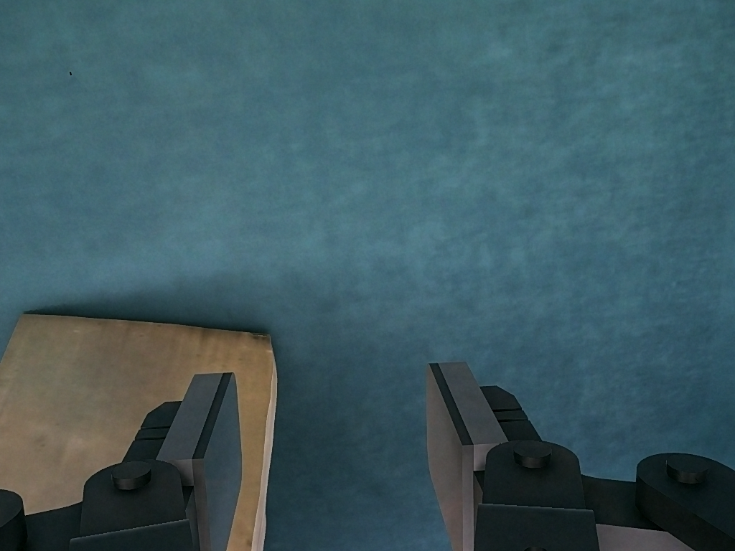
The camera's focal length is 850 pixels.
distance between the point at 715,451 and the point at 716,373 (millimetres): 67
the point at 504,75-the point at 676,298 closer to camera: point at 504,75
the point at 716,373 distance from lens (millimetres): 486
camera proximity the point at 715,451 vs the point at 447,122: point at 447,122
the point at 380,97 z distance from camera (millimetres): 380
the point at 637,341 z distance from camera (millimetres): 469
